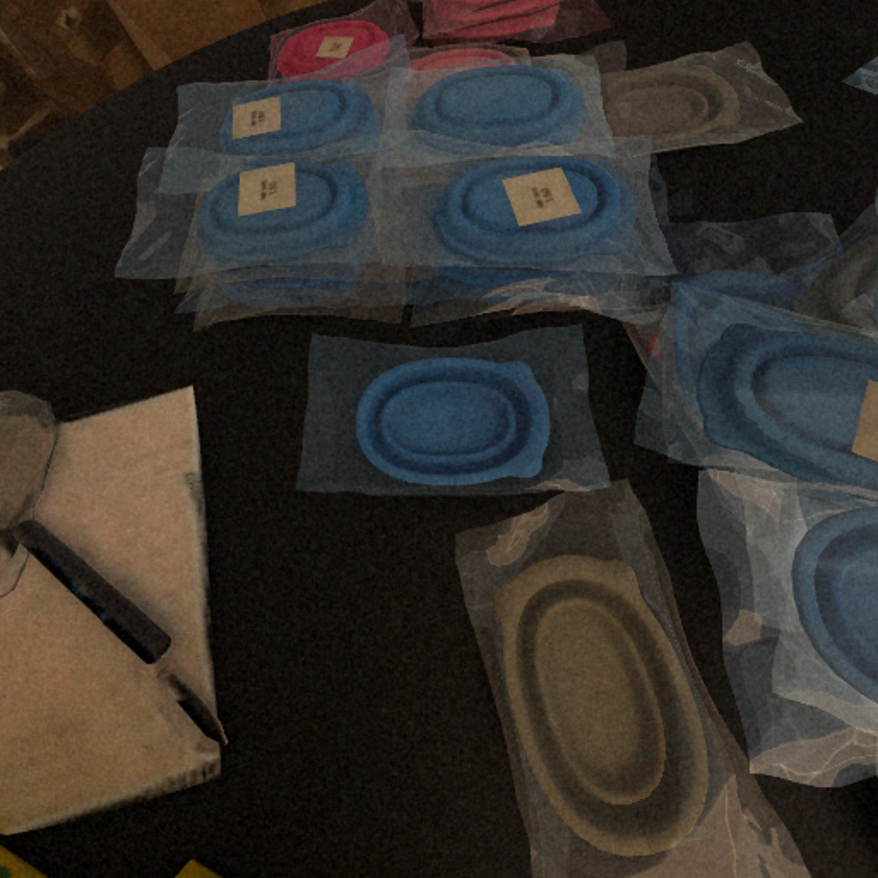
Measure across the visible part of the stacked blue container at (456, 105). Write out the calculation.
Real size ~ 16.0 cm
Edge pixels: (402, 113), (600, 95)
Size in pixels = sqrt((600 - 402)**2 + (113 - 95)**2) = 199 px
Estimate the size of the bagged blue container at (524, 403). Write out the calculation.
Real size ~ 20.9 cm
Edge pixels: (304, 416), (590, 407)
Size in pixels = sqrt((590 - 304)**2 + (416 - 407)**2) = 286 px
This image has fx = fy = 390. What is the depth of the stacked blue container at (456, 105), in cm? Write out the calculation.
Depth = focal length * real size / size in pixels = 390 * 16.0 / 199 = 31.4 cm
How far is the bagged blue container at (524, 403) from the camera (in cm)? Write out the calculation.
Depth = focal length * real size / size in pixels = 390 * 20.9 / 286 = 28.5 cm
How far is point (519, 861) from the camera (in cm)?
20.8
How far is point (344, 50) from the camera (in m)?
0.458
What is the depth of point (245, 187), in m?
0.309
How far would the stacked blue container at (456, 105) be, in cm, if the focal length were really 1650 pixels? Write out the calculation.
Depth = focal length * real size / size in pixels = 1650 * 16.0 / 199 = 132.7 cm
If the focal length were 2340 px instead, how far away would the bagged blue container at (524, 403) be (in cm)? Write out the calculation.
Depth = focal length * real size / size in pixels = 2340 * 20.9 / 286 = 171.0 cm
